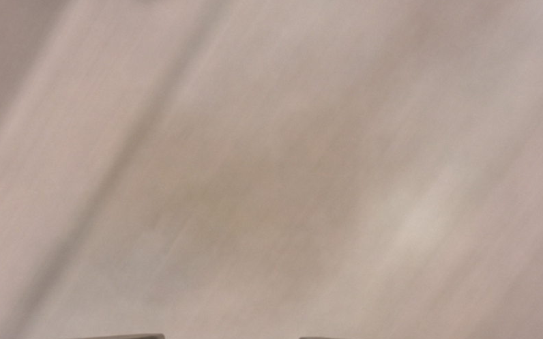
* **viewer distance to the spot at pixel (x=303, y=0) (cm):** 25.3
* **measured depth of the spot at pixel (x=304, y=144) (cm):** 25.9
* **real distance the spot at pixel (x=220, y=144) to the spot at pixel (x=29, y=149) (cm):** 7.0
* **depth reading for the spot at pixel (x=220, y=144) (cm):** 25.9
* **the spot at pixel (x=304, y=144)–the spot at pixel (x=182, y=35) distance (cm):** 5.8
* **the spot at pixel (x=177, y=65) distance from lens (cm):** 25.6
* **measured depth of the spot at pixel (x=182, y=35) (cm):** 25.5
* **the spot at pixel (x=416, y=16) camera depth (cm):** 25.3
